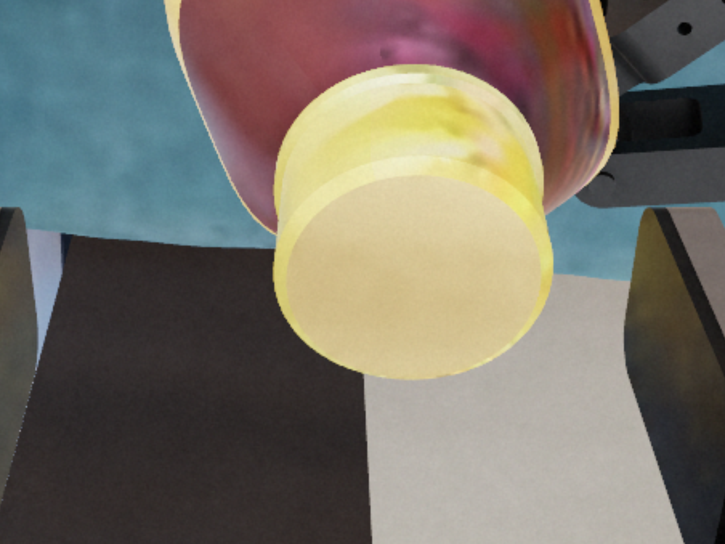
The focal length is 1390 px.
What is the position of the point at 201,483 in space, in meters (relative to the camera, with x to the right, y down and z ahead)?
(-0.063, 0.082, 0.540)

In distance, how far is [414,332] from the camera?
159 mm

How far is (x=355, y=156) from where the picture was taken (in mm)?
150

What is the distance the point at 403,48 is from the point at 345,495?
40.1cm

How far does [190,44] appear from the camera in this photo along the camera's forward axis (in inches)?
7.50

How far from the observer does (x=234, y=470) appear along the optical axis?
0.55 meters

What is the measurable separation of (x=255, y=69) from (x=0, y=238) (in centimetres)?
4.9

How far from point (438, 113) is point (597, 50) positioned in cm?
4.6

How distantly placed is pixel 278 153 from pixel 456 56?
0.03 m

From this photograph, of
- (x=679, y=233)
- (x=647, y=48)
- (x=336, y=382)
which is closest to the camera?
(x=679, y=233)

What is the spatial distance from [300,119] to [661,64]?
100 mm

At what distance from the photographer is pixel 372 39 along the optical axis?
17.0 cm

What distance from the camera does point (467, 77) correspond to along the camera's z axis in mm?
164

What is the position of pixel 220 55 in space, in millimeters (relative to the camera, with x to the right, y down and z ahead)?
(-19, -29, 183)

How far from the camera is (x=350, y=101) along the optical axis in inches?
6.37

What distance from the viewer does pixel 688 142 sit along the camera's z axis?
0.857 feet

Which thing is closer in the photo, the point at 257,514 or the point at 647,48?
the point at 647,48

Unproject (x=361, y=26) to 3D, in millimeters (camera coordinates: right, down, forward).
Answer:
(0, -30, 171)

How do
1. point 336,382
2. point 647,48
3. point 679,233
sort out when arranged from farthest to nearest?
point 336,382
point 647,48
point 679,233

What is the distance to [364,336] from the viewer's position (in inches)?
6.26

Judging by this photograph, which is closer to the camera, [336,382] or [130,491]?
[130,491]

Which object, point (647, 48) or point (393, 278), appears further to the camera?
point (647, 48)
